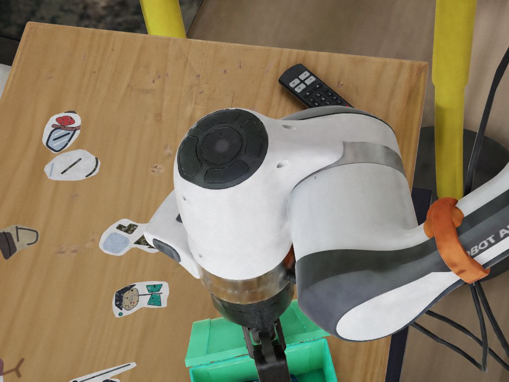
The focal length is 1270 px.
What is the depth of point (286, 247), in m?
1.01
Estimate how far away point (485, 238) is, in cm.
87.8
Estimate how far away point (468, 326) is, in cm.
232.9
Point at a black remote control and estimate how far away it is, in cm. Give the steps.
Position in the image: (320, 96)
Edge pixels: (305, 106), (325, 83)
Span in the image = √((325 - 305)² + (106 - 83)²) = 30 px
True span ≈ 3.7 cm
Depth = focal length · true span / span in the image = 1270 · 3.7 / 30 = 156.6 cm
